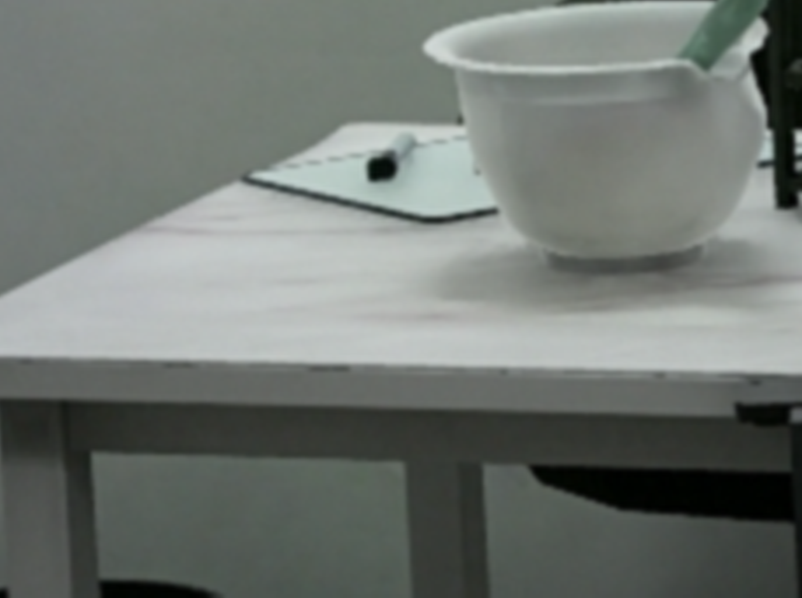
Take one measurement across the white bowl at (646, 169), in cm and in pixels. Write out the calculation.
Real size: about 17.1 cm
Edge pixels: (469, 147), (766, 129)
Apparent size = sqrt((766 - 469)^2 + (147 - 129)^2) = 298 px
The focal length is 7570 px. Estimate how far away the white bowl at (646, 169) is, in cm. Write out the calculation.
Distance = focal length * real size / apparent size = 7570 * 17.1 / 298 = 434.4 cm
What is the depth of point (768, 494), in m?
5.044
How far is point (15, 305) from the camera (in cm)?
433.4
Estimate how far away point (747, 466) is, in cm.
410.1
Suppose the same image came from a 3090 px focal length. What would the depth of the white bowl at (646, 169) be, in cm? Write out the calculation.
Distance = focal length * real size / apparent size = 3090 * 17.1 / 298 = 177.3 cm
